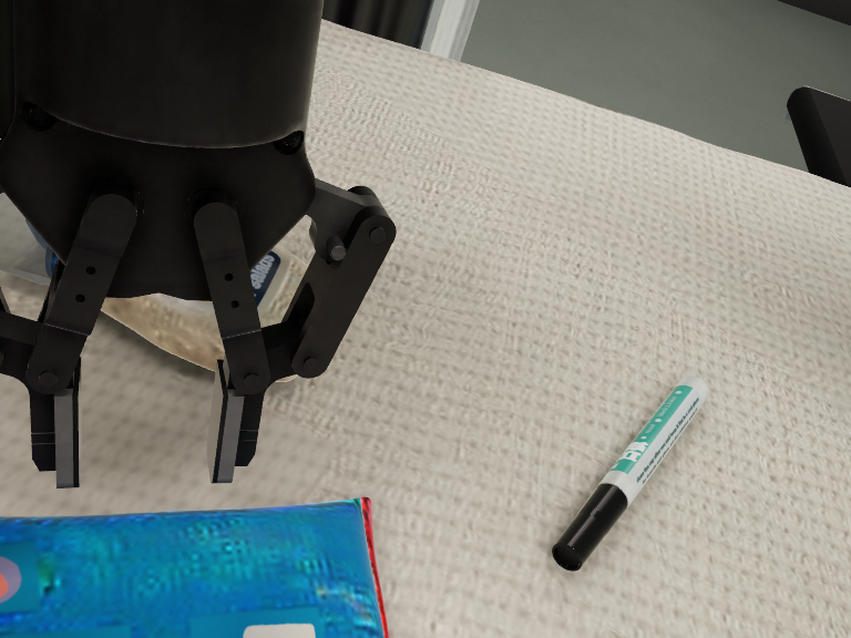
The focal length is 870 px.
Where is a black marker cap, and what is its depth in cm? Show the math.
Position in the image: (577, 543)
Endpoints: (575, 516), (603, 538)
Size in the image = √((603 - 575)² + (538 - 516)²) = 36 px
Actual size ≈ 1.5 cm
Depth = focal length · actual size / size in the image = 870 · 1.5 / 36 = 36.2 cm
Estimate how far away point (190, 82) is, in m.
0.198
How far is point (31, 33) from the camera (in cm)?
19.9
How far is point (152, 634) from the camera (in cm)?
26.5
